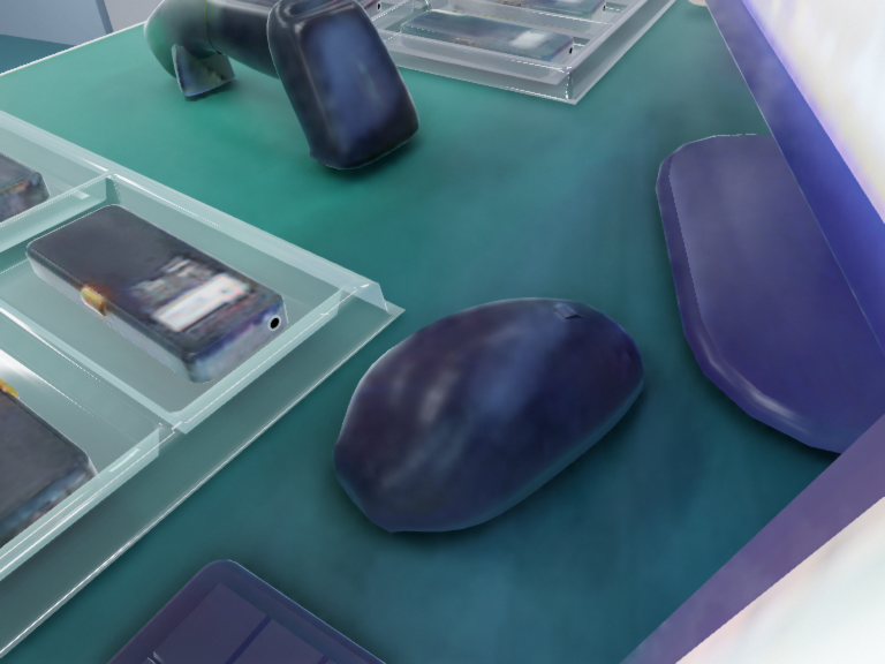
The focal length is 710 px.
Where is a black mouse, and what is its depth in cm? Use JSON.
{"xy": [445, 421], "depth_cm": 20.1}
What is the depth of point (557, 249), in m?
0.319
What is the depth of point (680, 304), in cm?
27.9
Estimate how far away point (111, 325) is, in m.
0.272
